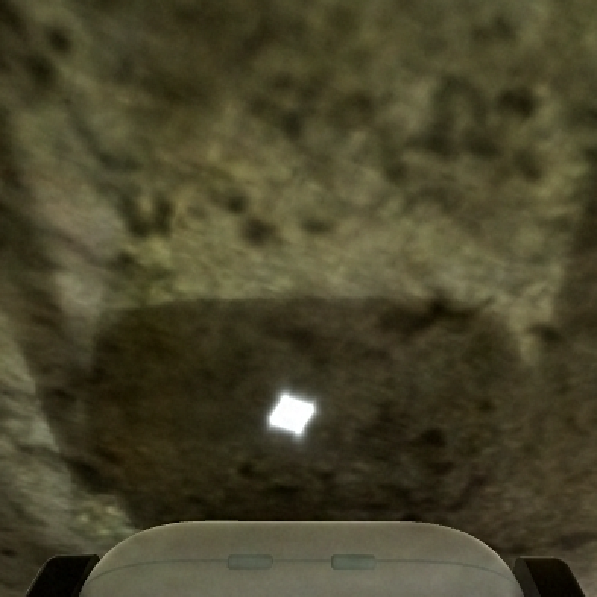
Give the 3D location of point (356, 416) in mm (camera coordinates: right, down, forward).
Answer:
(8, 17, 87)

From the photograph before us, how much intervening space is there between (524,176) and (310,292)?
27mm

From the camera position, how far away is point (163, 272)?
0.07 meters

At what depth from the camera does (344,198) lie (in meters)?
0.07

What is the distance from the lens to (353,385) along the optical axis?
84mm

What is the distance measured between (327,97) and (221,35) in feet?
0.04

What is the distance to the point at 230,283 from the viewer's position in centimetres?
7.4

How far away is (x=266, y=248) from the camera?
0.07 m

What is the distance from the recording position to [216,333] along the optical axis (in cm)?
7.9

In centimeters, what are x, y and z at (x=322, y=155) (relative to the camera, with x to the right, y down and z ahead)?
(0.3, -1.5, 6.5)

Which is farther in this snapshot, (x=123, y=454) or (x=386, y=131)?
(x=123, y=454)

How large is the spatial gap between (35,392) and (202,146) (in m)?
0.04

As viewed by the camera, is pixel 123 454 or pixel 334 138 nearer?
pixel 334 138

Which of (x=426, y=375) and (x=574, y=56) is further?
(x=426, y=375)

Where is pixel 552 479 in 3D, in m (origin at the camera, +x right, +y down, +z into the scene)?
(0.040, 0.029, 0.095)

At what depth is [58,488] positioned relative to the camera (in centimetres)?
9.7

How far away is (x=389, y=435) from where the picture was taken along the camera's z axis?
9.0cm

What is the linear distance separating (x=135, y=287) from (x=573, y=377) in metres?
0.06

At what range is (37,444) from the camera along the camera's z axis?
0.09 meters
